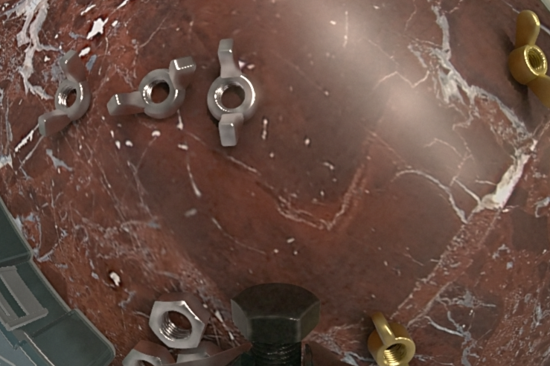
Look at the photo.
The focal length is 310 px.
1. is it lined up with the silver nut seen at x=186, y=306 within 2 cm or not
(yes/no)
no
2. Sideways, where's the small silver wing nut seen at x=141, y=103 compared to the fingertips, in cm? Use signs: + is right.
-5.8
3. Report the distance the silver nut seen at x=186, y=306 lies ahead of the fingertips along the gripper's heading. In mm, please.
17
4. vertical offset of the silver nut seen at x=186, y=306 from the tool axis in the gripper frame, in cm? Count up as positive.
+1.2
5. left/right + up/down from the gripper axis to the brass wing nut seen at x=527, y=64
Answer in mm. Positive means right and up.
[+120, +118]
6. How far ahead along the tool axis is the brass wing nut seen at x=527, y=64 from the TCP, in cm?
1.2
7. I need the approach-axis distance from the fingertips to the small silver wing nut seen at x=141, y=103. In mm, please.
15
